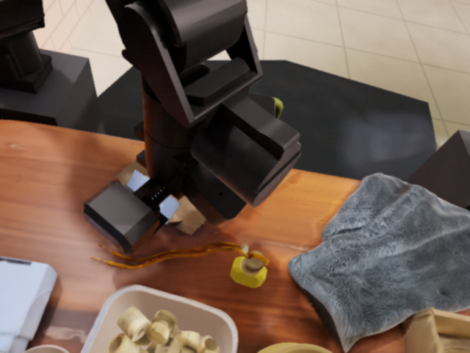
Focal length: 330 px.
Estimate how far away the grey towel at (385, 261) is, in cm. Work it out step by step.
True span ≈ 17.5 cm
Endpoints: (359, 187), (406, 318)
Span in the image = √((406 - 359)² + (318 - 187)²) = 139 px
Distance = focal length · true span / span in the image = 330 · 17.5 / 139 = 41.5 cm
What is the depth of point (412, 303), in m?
0.366
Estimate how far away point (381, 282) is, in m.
0.384
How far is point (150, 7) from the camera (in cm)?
17.9
